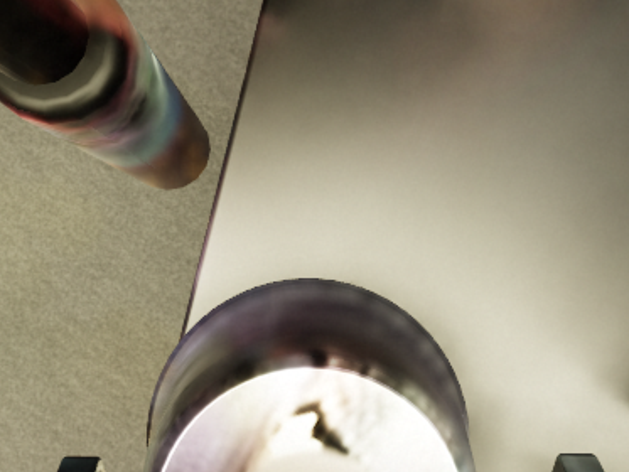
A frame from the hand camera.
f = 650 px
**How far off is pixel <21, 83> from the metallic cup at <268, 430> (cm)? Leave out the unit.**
7.7

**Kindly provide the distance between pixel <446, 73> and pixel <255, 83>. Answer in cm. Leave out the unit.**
4.8

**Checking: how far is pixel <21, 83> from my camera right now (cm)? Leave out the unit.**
11.8

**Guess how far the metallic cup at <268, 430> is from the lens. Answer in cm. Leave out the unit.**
10.7

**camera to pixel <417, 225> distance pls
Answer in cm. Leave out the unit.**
16.2

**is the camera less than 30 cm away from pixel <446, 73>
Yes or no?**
yes

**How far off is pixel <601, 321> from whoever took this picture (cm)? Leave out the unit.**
16.2

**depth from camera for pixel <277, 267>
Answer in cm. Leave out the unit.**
16.1

